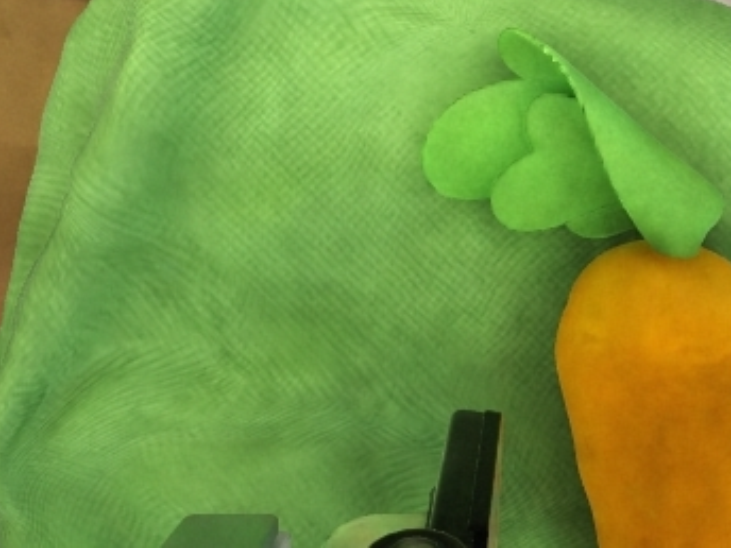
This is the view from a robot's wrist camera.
### In the eye-in-hand camera, how far vertically is the point at (x=156, y=487) from the gripper's approach line?
4.0 centimetres down

### Guess how far the carrot plush toy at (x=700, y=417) is from the lens.
19.7 centimetres

### After a 5 centimetres push forward along its pointing axis, is the end effector still shy of the point at (x=519, y=236)? (Y/N)
Y

### How far is the point at (x=519, y=236) laterally from where the fingertips are?
3.3 centimetres to the left

### State the gripper-frame displacement from the fingertips to the point at (x=593, y=113).
1.9 centimetres to the left, 4.6 centimetres up, 4.4 centimetres forward

### What distance along the pointing axis separates the jaws from the point at (x=156, y=487)?
6.4 centimetres

### Tell me which way, left or right, the TCP should go for the point at (x=156, y=487).
left

### To aim the TCP right at the point at (x=519, y=236), is that up or down in the image?
up

